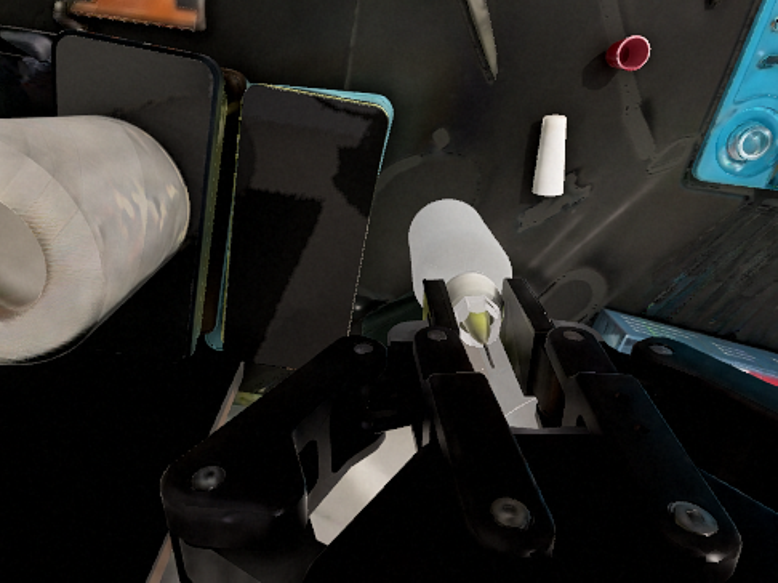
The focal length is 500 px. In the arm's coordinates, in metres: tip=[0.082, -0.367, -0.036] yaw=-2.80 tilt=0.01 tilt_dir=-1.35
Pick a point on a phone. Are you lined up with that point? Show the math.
Phone: pixel (95, 87)
Where the gripper would land: (467, 296)
Gap right in the picture ≈ -0.166 m
Gap up in the picture ≈ 0.065 m
Picture right, in the arm's axes = (cos(yaw), sin(yaw)) = (cos(-2.80), sin(-2.80)) = (-0.942, -0.335)
Picture up, in the arm's axes = (-sin(yaw), cos(yaw)) = (0.335, -0.942)
Move = gap right * picture right + gap up * picture up = -0.166 * (-0.942, -0.335) + 0.065 * (0.335, -0.942) = (0.178, -0.006) m
New position = tip + move = (0.082, -0.367) + (0.178, -0.006) = (0.260, -0.373) m
Length of the move = sqrt(0.178^2 + (-0.006)^2) = 0.178 m
Lined up (within 0.02 m)? 0.178 >= 0.02, so no
